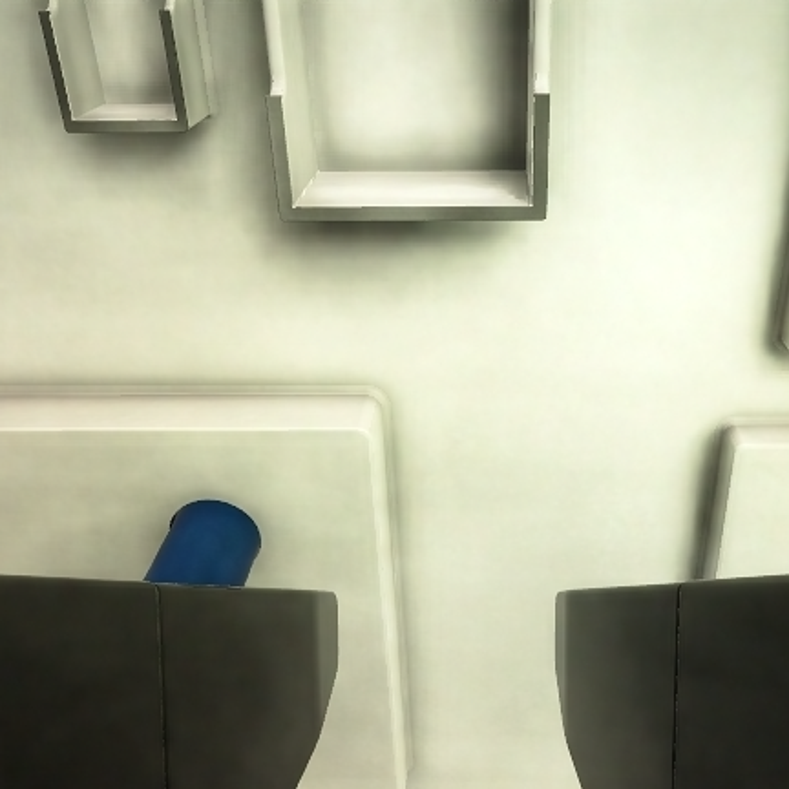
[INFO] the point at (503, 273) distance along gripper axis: 41mm
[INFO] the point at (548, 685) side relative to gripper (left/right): right
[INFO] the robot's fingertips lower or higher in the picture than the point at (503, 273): lower
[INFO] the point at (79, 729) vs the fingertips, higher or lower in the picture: lower
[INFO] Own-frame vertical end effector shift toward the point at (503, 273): up
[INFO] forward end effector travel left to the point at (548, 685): 78mm
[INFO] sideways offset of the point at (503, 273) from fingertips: right: 8mm
